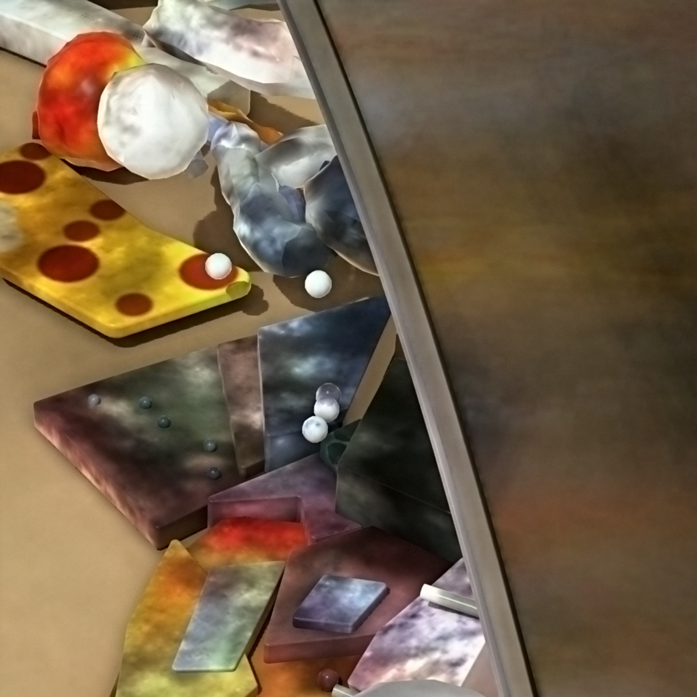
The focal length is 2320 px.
From the look of it, the yellow spotted wedge at x=46, y=259 is fifty-six centimetres from the camera.
The spot at pixel x=226, y=155 is at a depth of fifty-six centimetres.
The spot at pixel x=208, y=389 has a depth from the camera of fifty-three centimetres.
The camera sees the spot at pixel x=552, y=203 at a depth of thirty centimetres.
The camera sees the spot at pixel x=340, y=227 at a depth of fifty-three centimetres.
Of the spot at pixel x=519, y=203 and the spot at pixel x=272, y=500, the shallower in depth is the spot at pixel x=519, y=203.
The yellow spotted wedge at x=46, y=259 and the spot at pixel x=519, y=203 sit about twenty-six centimetres from each other.
